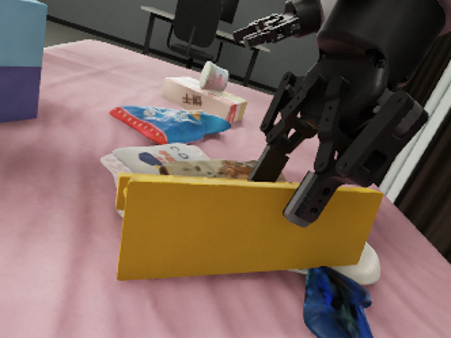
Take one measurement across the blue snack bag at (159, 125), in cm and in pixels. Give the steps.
Actual size ≈ 16.3 cm
Edges: (123, 122), (225, 131)
Size in pixels = √((225 - 123)² + (131 - 122)²) = 102 px
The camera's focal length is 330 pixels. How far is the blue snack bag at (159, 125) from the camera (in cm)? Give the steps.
Distance from the camera = focal length × actual size / size in pixels = 330 × 16.3 / 102 = 52.7 cm
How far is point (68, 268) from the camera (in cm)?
23.2
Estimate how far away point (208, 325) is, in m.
0.227
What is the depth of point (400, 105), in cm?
18.9
